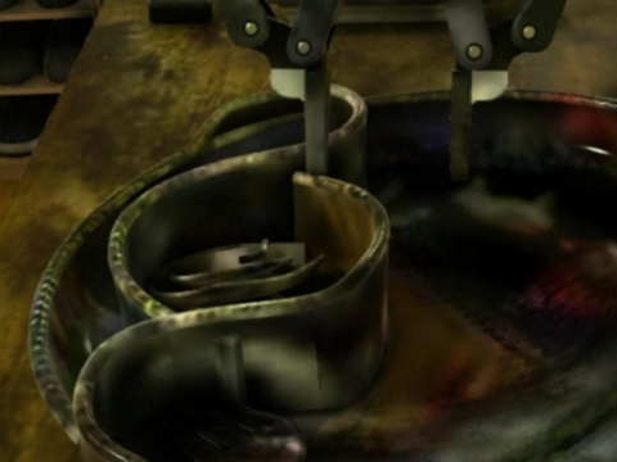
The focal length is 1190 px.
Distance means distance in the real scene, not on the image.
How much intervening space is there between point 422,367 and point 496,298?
5.1cm

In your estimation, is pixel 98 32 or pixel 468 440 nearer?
pixel 468 440

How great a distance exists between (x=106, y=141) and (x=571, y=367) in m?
0.287

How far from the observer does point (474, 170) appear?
1.711ft

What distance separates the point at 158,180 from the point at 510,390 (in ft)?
0.578

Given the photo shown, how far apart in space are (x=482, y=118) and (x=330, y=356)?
6.83 inches

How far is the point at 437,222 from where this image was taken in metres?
0.499

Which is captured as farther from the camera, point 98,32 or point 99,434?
point 98,32

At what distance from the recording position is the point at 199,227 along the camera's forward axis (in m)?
0.477

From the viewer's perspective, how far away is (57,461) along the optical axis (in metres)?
0.406

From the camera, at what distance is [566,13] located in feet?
2.346

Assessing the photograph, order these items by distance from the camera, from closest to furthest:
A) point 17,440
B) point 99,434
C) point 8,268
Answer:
1. point 99,434
2. point 17,440
3. point 8,268

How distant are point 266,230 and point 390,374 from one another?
94 millimetres

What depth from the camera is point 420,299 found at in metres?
0.462

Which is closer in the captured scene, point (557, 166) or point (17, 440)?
point (17, 440)

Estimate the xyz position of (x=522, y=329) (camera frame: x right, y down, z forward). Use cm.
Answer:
(7.9, 3.6, 44.3)

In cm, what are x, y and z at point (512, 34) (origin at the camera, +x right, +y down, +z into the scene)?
(6.8, -6.6, 39.9)

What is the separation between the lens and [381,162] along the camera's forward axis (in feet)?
1.741

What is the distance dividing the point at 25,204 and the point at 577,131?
0.254 metres

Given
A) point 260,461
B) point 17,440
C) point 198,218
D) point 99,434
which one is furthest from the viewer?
point 198,218

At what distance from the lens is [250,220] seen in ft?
1.590

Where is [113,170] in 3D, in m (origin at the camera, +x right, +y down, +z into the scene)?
(-0.095, -0.030, 0.581)

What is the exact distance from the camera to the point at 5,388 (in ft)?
1.448
